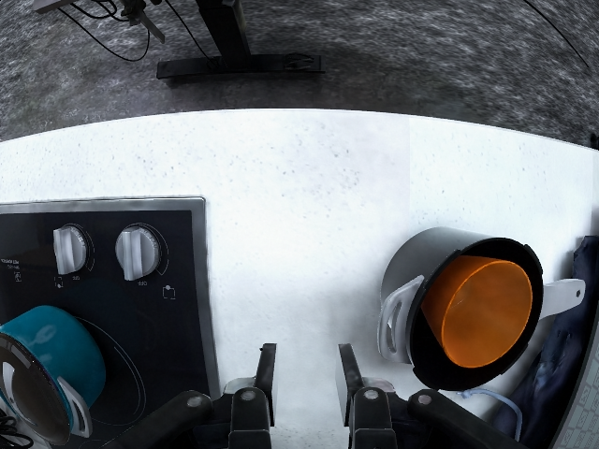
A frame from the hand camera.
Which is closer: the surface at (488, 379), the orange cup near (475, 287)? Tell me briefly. Going with the surface at (488, 379).
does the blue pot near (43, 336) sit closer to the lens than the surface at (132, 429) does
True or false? false
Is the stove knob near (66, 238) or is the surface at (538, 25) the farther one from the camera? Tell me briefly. The surface at (538, 25), I'd say.
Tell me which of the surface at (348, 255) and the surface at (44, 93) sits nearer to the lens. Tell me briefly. Closer: the surface at (348, 255)
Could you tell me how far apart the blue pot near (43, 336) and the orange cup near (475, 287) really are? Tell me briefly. approx 14.4in
